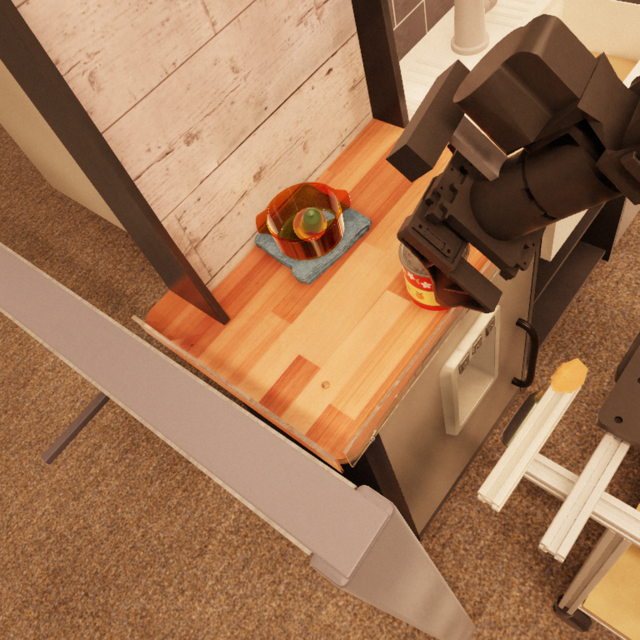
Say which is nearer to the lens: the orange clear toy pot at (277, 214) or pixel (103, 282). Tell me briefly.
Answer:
The orange clear toy pot at (277, 214) is in front.
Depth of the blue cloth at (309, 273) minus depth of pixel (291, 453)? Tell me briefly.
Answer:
Just about 365 mm.
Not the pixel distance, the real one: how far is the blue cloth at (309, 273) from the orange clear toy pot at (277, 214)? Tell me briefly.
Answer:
Around 82 mm, point to point.
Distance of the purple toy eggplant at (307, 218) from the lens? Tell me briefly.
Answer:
Depth: 595 mm.
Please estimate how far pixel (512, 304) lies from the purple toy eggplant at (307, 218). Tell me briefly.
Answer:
My estimate is 333 mm.
